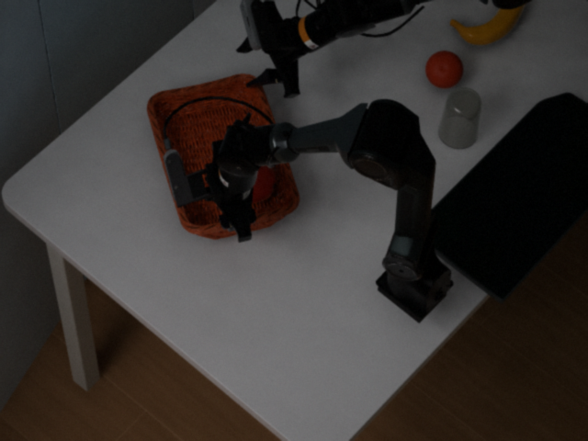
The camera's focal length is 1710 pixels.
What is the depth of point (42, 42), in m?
2.835
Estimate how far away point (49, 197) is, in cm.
279.8
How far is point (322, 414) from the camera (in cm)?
261.6
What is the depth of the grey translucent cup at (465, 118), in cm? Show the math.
True span: about 6.4 cm
Opposite edges: (442, 115), (480, 120)
Apparent span = sqrt((480 - 442)^2 + (120 - 115)^2) = 38 px
Distance from the camera = focal length * true span / apparent span = 1710 * 6.4 / 38 = 288.0 cm
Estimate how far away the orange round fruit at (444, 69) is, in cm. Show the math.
True span: about 6.5 cm
Opposite edges: (444, 50), (444, 89)
Apparent span = 89 - 50 = 39 px
Distance from the camera = focal length * true span / apparent span = 1710 * 6.5 / 39 = 285.0 cm
